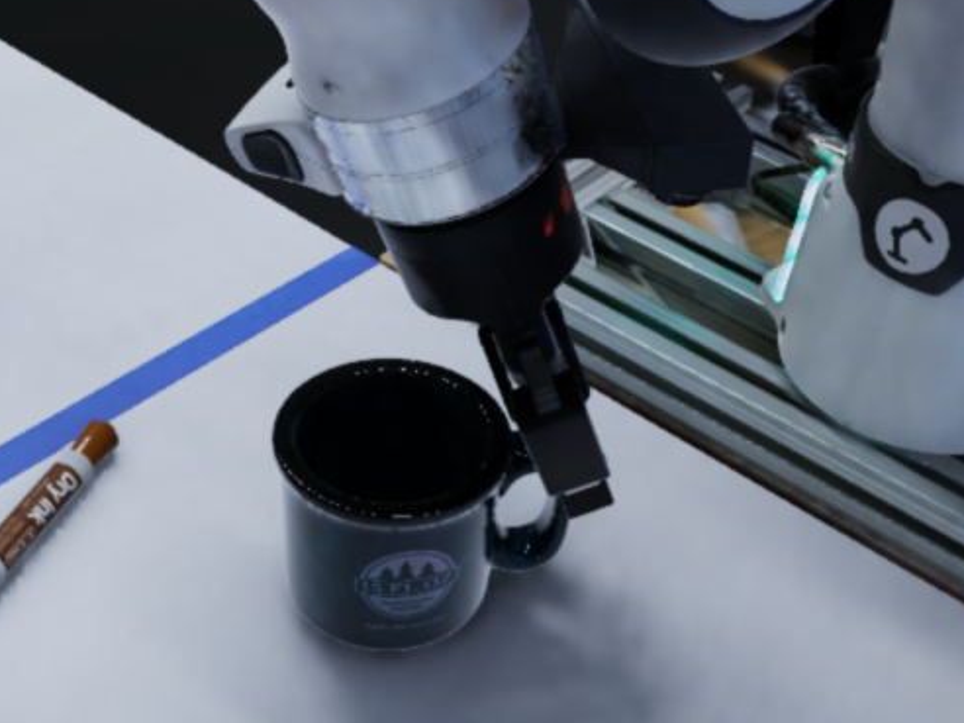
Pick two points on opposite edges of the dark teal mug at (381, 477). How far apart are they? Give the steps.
True size ~ 13.0 cm
Endpoints: (318, 374), (469, 619)
Size in pixels = sqrt((469 - 318)**2 + (619 - 374)**2) = 288 px
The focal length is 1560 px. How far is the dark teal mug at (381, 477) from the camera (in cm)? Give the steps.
Distance = focal length * true size / size in pixels = 1560 * 13.0 / 288 = 70.4 cm
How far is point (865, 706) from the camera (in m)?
0.704
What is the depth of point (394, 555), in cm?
65.9
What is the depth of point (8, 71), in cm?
105.1
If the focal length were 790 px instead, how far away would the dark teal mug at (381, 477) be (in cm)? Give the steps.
Distance = focal length * true size / size in pixels = 790 * 13.0 / 288 = 35.7 cm
